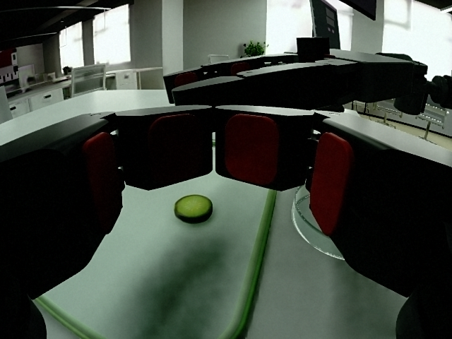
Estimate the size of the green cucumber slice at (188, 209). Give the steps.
True span: about 3.2 cm
Opposite edges: (173, 209), (212, 209)
Span in pixels = 212 - 173 = 39 px
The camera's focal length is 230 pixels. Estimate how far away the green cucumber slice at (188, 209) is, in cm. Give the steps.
Depth = focal length * true span / span in pixels = 230 * 3.2 / 39 = 18.9 cm
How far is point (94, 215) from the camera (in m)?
0.065
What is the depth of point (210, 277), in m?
0.131
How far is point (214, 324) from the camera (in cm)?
10.3
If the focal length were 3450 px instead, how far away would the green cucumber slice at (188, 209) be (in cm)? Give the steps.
Depth = focal length * true span / span in pixels = 3450 * 3.2 / 39 = 283.1 cm
